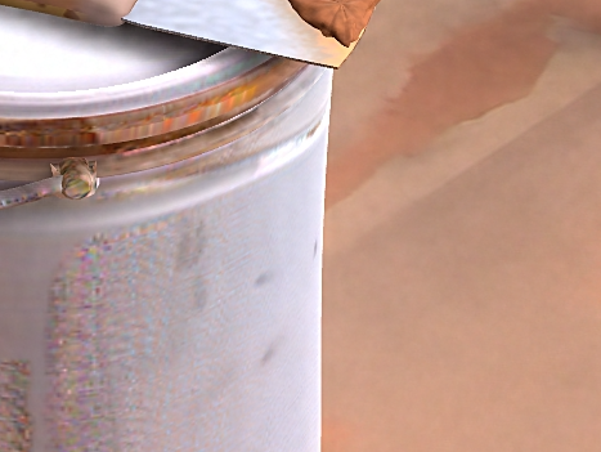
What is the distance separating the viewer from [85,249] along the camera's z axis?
140.2cm

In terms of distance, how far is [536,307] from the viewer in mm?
1635

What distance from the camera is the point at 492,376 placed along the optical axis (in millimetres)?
1604

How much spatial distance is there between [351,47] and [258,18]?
31mm

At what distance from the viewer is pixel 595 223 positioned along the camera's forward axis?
167.3 cm

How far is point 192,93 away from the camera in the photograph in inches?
54.59

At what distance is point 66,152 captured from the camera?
1.379 m

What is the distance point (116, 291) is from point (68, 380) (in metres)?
0.034

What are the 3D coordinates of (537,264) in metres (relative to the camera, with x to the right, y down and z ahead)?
(0.080, 0.013, 1.653)

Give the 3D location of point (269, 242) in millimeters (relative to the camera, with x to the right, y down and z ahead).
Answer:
(-9, 5, 1443)

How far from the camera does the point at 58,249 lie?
140.0 centimetres

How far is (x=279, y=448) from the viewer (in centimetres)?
149.8

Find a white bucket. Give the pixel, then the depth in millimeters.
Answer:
(54, 331), 1418 millimeters

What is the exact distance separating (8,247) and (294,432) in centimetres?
14.4

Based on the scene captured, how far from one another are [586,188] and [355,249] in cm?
8.8
